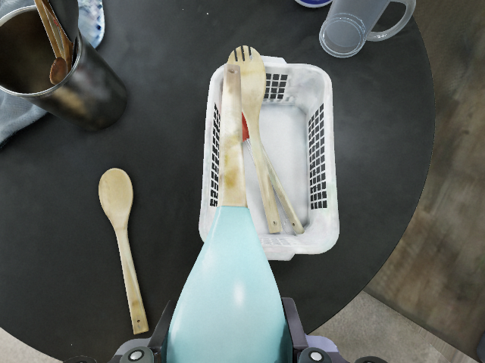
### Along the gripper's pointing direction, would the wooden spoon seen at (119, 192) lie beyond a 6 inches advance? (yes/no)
Yes

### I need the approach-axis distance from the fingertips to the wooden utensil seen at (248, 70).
11.4 inches

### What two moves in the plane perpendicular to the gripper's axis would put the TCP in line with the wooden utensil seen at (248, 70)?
0.6 inches right and 8.5 inches up

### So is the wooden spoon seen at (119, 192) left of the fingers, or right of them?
Left

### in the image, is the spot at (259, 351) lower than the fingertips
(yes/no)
Yes

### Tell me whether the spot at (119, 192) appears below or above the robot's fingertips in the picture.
Above

